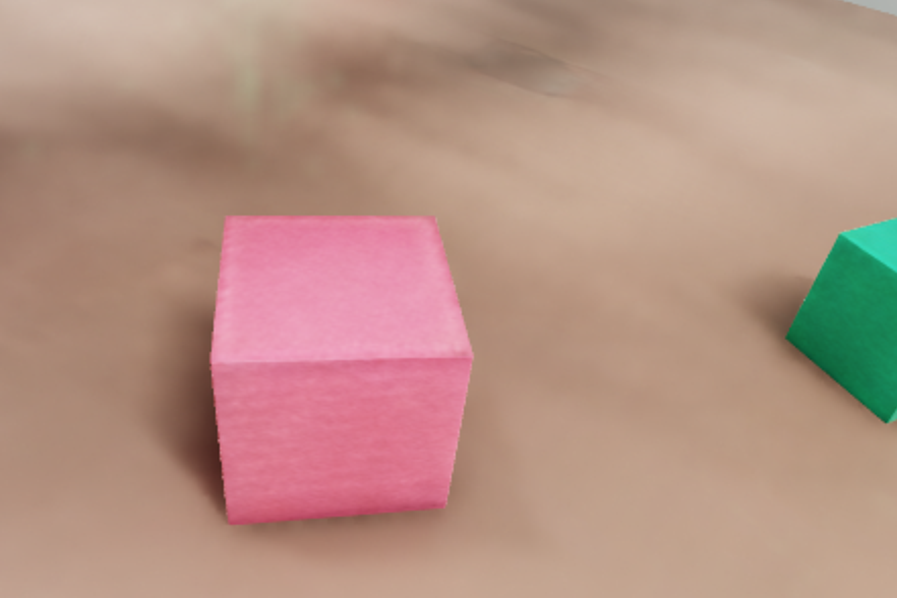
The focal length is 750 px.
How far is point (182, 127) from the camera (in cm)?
37.2
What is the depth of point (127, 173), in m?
0.332
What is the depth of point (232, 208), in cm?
32.1
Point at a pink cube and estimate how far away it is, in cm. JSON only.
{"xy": [336, 324], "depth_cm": 17.9}
